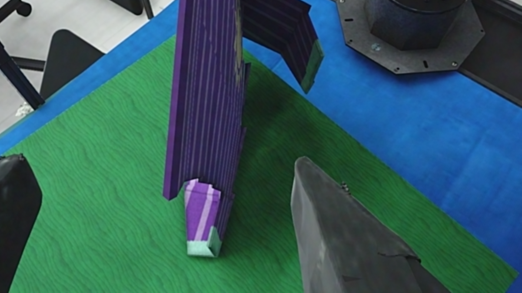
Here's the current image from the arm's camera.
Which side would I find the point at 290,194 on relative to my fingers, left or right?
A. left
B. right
B

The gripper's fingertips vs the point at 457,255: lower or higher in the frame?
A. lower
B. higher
B

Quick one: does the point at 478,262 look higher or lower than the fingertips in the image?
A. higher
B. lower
B

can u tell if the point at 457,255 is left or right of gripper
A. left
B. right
B

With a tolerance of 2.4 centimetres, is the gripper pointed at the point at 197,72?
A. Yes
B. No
B

